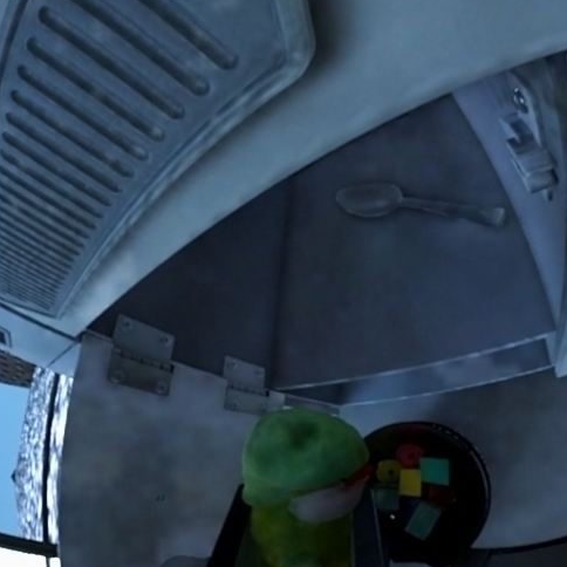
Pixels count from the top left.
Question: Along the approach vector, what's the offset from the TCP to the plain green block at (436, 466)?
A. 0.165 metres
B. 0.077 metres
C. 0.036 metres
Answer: A. 0.165 metres

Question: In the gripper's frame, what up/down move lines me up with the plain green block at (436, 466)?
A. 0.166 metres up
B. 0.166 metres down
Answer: B. 0.166 metres down

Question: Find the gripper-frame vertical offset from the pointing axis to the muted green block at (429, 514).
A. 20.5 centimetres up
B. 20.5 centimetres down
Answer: B. 20.5 centimetres down

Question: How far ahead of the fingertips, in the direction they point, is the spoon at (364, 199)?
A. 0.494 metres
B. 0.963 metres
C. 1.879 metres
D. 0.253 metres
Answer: D. 0.253 metres

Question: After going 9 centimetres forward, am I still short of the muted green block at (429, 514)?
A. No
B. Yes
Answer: B. Yes

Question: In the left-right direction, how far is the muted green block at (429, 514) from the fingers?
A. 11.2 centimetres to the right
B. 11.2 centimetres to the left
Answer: A. 11.2 centimetres to the right

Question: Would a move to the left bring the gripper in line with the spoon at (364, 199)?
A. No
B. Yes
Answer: A. No

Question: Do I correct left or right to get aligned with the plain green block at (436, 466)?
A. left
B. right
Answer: B. right

